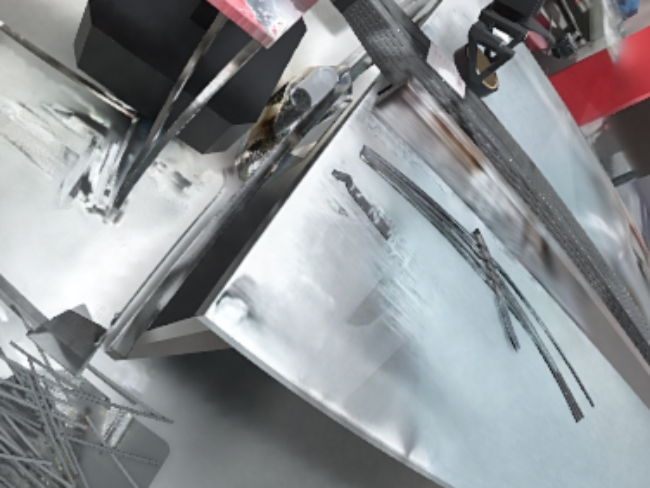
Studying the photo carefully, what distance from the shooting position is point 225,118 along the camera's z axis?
123.1 centimetres

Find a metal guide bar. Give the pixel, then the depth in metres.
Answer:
(441,146), 0.732 metres

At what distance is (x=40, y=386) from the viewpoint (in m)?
0.95

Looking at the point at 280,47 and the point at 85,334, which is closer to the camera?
the point at 85,334

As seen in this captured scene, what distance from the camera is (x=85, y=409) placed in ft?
3.37

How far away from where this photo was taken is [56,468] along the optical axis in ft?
3.07

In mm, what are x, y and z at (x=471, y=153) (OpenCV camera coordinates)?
(237, -147, 723)

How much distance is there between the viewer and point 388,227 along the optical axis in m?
0.67

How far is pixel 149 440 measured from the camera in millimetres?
1105

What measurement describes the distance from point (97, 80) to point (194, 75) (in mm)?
317

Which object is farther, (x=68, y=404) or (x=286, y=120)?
(x=286, y=120)

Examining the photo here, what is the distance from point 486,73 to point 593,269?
551mm

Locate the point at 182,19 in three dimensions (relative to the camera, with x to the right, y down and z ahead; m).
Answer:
(-0.429, -0.638, 1.210)

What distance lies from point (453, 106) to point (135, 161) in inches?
38.03

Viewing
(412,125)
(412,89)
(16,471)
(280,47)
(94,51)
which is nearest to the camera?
(412,89)

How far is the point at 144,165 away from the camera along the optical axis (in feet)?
3.23

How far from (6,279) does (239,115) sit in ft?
2.53

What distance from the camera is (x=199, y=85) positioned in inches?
47.30
